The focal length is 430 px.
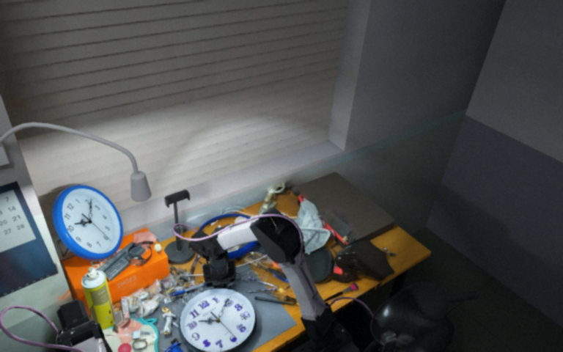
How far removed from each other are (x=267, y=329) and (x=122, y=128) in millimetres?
812

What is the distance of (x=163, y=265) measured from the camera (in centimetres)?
143.3

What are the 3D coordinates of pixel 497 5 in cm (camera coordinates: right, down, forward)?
(109.2, -86.2, 215.6)

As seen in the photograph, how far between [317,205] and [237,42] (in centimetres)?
72.4

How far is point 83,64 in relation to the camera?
1.25 metres

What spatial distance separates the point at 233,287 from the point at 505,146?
1811 mm

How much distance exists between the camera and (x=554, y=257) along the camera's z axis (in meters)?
2.38

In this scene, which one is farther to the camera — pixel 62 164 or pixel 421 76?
pixel 421 76

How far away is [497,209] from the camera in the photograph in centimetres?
258.2

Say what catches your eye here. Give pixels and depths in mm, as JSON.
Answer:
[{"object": "flat dark case", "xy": [341, 207], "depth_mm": 1778}, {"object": "yellow spray can", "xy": [102, 303], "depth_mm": 1231}, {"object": "white wall clock", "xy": [204, 329], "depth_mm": 1281}]

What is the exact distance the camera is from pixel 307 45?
1.72 metres

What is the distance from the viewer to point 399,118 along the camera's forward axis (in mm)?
2161

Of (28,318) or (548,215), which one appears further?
(548,215)

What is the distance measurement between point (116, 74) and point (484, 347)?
2.28 meters

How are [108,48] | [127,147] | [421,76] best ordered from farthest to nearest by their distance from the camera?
[421,76]
[127,147]
[108,48]

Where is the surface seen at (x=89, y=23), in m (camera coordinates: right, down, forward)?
(-0.538, -0.429, 1.197)

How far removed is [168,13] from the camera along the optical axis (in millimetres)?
1314

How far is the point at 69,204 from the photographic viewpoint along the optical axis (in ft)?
4.40
